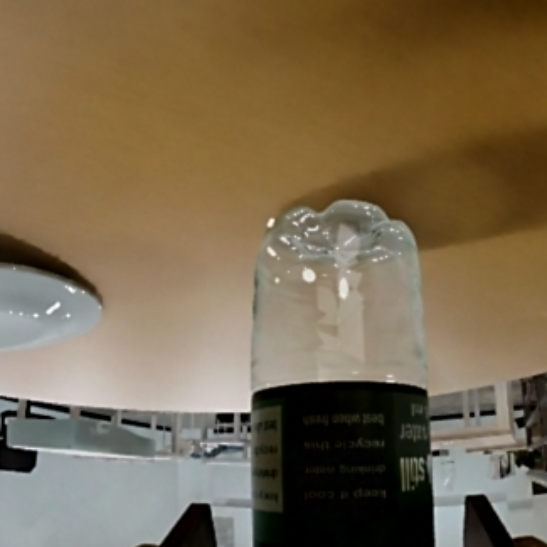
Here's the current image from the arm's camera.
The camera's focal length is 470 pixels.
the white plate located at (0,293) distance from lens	8.1 inches
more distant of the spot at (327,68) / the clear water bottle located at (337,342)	the clear water bottle located at (337,342)
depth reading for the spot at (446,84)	4.3 inches
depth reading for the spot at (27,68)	4.2 inches
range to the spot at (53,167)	5.8 inches
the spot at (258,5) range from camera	3.7 inches
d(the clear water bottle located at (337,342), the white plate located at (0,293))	6.6 inches
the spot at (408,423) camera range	5.1 inches
